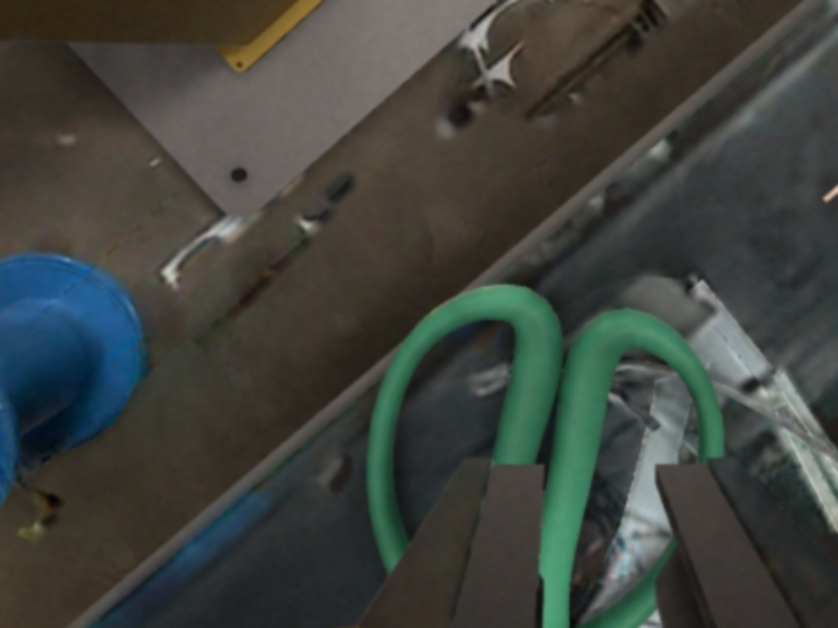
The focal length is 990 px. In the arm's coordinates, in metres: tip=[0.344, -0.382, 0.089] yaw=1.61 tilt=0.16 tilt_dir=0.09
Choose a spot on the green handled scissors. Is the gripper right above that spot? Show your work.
Green handled scissors: pixel (568, 484)
Where the gripper would land: (578, 327)
Gap right in the image ≈ -0.002 m
Gap up in the image ≈ -0.037 m
Image right, in the arm's axes = (cos(yaw), sin(yaw)) = (cos(1.61), sin(1.61)) = (-0.039, 0.999)
Image up, in the arm's axes = (-sin(yaw), cos(yaw)) = (-0.999, -0.039)
Move = gap right × image right + gap up × image up = -0.002 × (-0.039, 0.999) + (-0.037) × (-0.999, -0.039) = (0.037, -0.001) m
New position = tip + move = (0.344, -0.382) + (0.037, -0.001) = (0.381, -0.383) m
Distance to move = √(0.037² + (-0.001)²) = 0.037 m
Lined up (within 0.02 m)? 0.037 ≥ 0.02, so no
